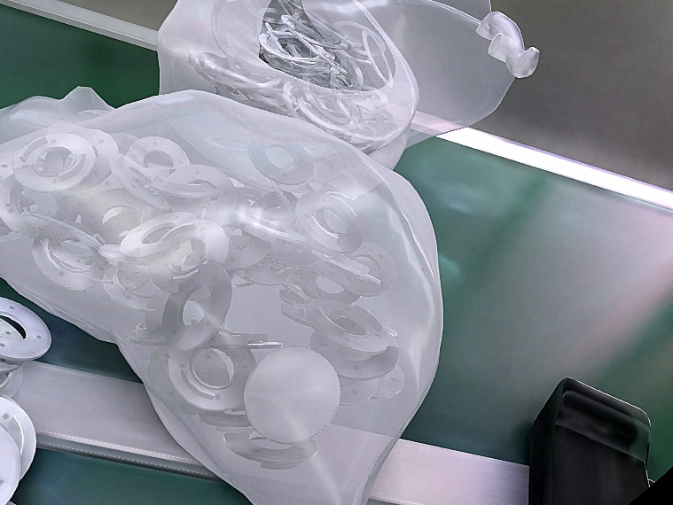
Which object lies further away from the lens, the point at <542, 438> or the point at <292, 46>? the point at <292, 46>
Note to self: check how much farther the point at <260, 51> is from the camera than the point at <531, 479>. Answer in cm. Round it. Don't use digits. eleven centimetres
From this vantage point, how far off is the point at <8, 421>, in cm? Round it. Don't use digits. twenty-three centimetres
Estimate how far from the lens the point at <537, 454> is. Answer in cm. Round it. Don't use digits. thirty-three centimetres
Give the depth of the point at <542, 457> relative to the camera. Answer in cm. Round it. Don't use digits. thirty-two centimetres
